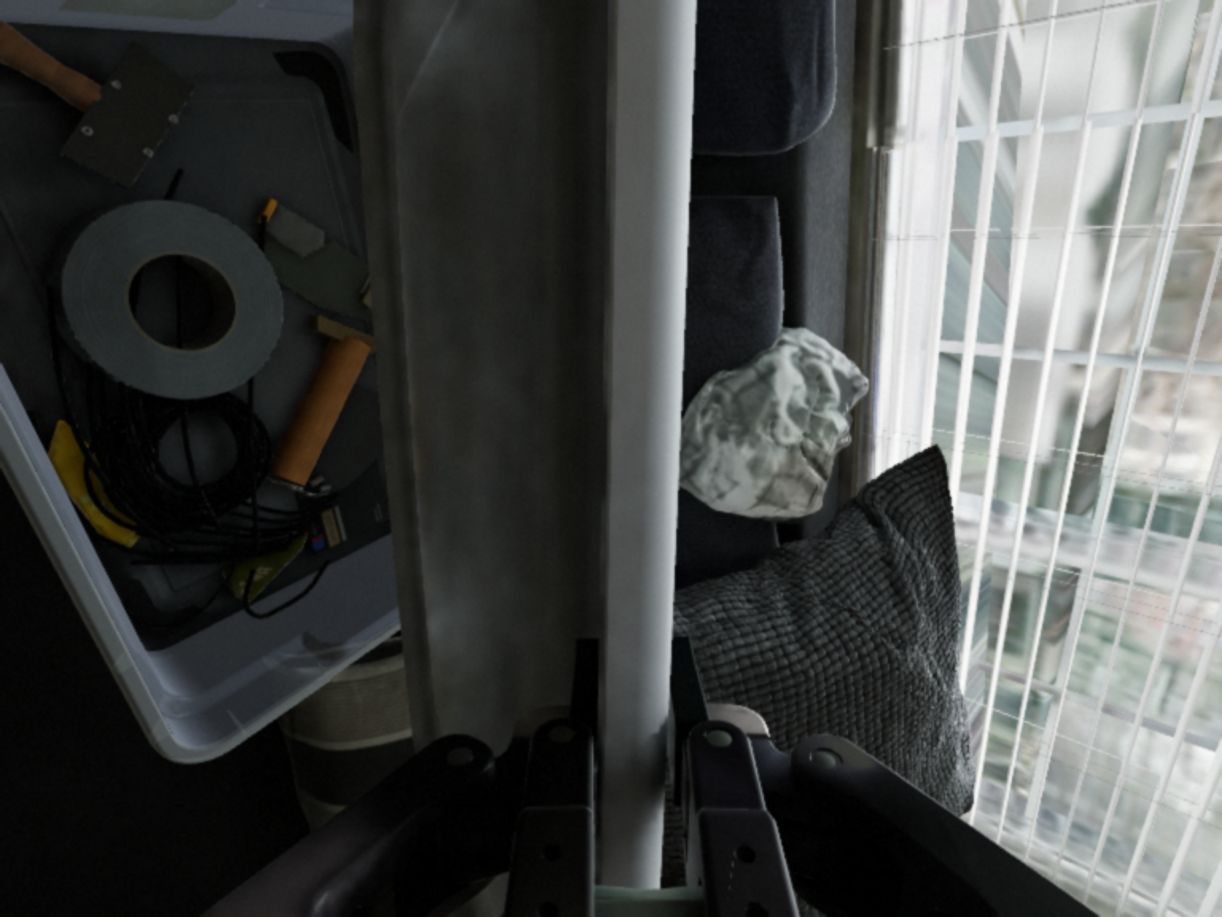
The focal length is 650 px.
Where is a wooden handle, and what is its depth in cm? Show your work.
Pixel: (315, 430)
Edge pixels: (285, 478), (345, 325)
Size in pixels = √((345 − 285)² + (478 − 325)²) = 164 px
True size ≈ 16.4 cm
Depth = focal length × true size / size in pixels = 650 × 16.4 / 164 = 65.0 cm
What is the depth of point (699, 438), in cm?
66.8
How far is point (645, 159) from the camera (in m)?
0.104
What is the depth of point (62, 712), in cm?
56.1
